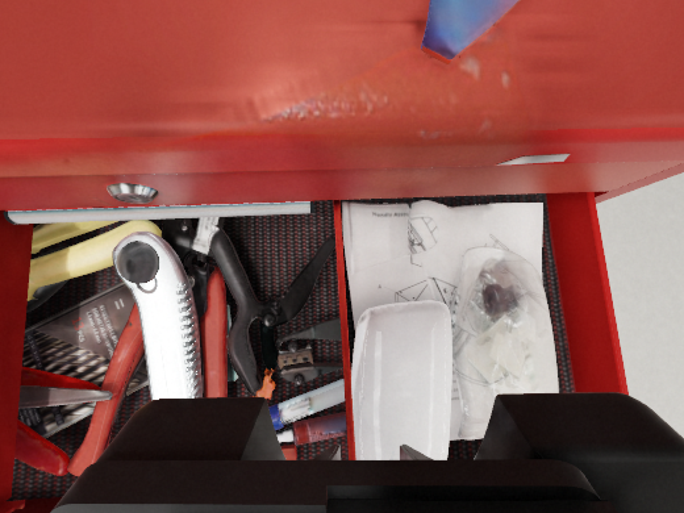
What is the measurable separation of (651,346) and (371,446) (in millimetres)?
1529

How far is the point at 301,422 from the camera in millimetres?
240

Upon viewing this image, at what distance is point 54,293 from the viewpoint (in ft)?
0.811

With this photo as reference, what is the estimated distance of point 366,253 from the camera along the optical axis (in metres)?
0.220

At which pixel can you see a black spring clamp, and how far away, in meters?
[229, 261], 0.240 meters

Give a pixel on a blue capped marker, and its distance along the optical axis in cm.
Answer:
(329, 399), 23.8 cm

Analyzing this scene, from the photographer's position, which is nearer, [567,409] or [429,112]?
[567,409]

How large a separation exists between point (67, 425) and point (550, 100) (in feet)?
1.092

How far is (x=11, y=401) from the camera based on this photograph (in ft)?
0.636

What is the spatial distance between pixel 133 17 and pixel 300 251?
176 mm

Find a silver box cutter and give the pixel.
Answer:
(166,292)

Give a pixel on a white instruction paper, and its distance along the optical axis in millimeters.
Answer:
(399,257), 222 millimeters

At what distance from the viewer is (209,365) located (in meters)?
0.231

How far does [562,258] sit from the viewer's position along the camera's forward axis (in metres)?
0.234

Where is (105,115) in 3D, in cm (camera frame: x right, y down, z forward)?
(-8.1, -4.9, 11.2)

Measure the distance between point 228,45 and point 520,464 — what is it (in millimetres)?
143

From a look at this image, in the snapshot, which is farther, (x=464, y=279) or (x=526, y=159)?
(x=464, y=279)

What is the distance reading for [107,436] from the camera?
0.218 meters

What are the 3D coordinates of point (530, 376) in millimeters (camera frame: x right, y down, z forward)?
(117, 75, 211)

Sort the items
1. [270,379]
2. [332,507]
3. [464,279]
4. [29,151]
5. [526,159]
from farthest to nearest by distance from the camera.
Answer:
[270,379] → [464,279] → [526,159] → [29,151] → [332,507]

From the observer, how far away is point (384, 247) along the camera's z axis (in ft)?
0.725
